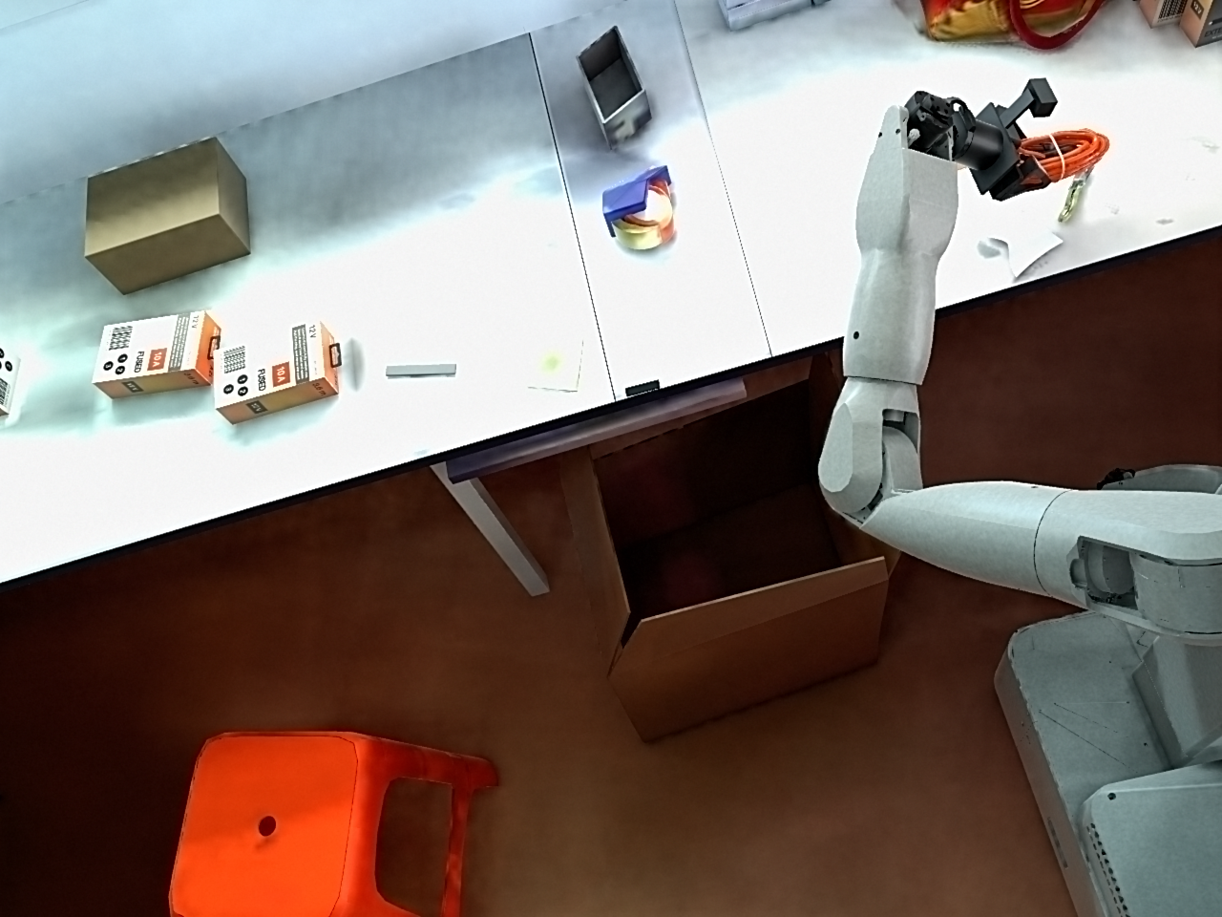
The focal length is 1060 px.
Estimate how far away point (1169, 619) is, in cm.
97.0
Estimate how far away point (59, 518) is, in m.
1.573
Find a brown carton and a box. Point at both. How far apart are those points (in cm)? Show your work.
Brown carton: at (726, 602), depth ≈ 152.2 cm
Box: at (118, 367), depth ≈ 161.6 cm
Gap across the image ≈ 97.6 cm
Depth gap = 161.6 - 152.2 = 9.4 cm
Straight-line distance = sqrt(gap across the image^2 + depth gap^2) = sqrt(97.6^2 + 9.4^2) = 98.1 cm
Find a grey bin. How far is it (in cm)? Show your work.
Location: (629, 106)
Edges: (589, 98), (639, 77)
Size in the image = sqrt((639 - 589)^2 + (98 - 77)^2) = 54 px
True size ≈ 9.0 cm
Depth = focal length * true size / size in the image = 1060 * 9.0 / 54 = 176.7 cm
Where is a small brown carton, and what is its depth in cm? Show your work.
Location: (196, 192)
Edges: (85, 243), (247, 190)
Size in the image = sqrt((247 - 85)^2 + (243 - 190)^2) = 170 px
True size ≈ 26.6 cm
Depth = focal length * true size / size in the image = 1060 * 26.6 / 170 = 165.9 cm
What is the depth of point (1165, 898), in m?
1.403
